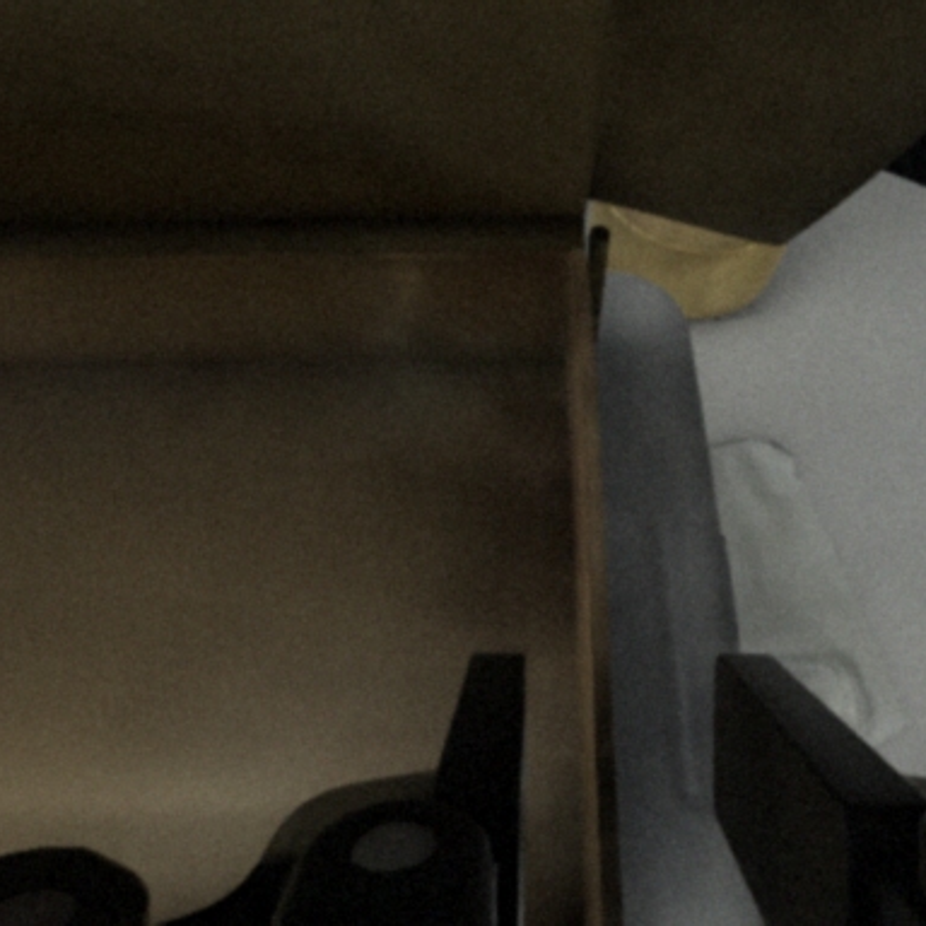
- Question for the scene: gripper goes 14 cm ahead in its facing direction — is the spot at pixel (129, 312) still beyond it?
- nope
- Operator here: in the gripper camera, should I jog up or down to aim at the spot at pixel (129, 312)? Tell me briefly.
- Move the hand up.
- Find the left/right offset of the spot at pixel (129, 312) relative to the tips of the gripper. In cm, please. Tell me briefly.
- Probably 10.0 cm left.
